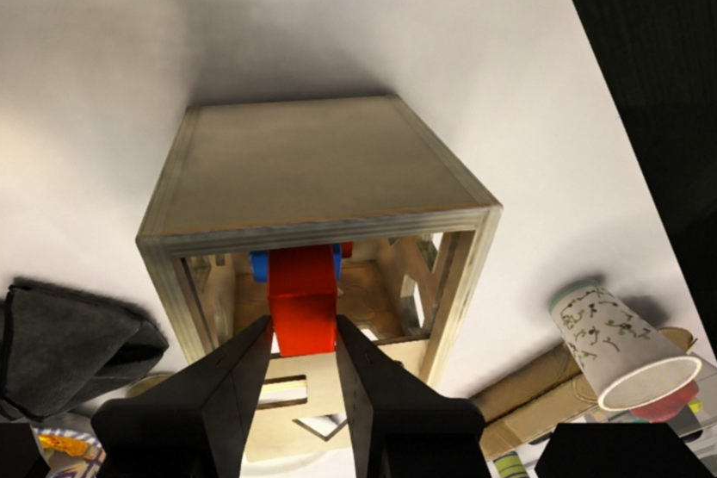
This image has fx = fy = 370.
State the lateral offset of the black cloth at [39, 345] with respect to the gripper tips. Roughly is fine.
Left by 23 centimetres
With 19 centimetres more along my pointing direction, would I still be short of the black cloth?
No
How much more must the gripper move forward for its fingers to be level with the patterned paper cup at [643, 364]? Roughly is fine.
Approximately 10 centimetres
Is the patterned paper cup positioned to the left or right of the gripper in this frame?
Right
